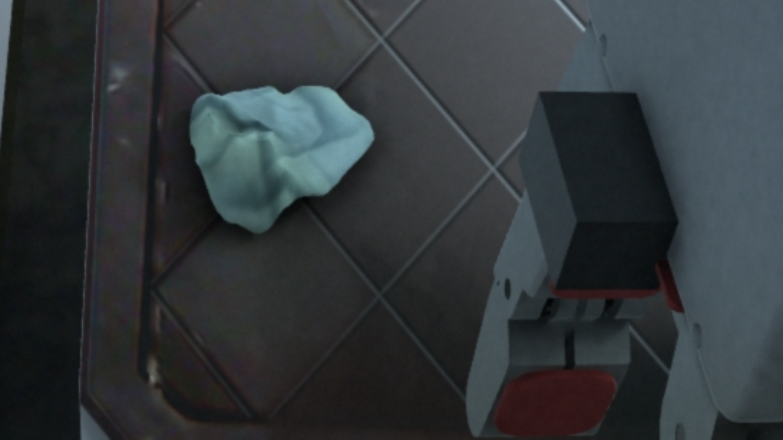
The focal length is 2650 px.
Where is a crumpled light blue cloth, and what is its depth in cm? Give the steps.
Location: (254, 171)
Edges: (205, 181), (340, 97)
Span in pixels = sqrt((340 - 205)^2 + (181 - 97)^2) = 159 px
Actual span ≈ 6.2 cm
Depth = focal length * actual span / span in pixels = 2650 * 6.2 / 159 = 103.3 cm
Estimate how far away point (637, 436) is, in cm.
94.9
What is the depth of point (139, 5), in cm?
101.3
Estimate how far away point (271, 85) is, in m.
1.002
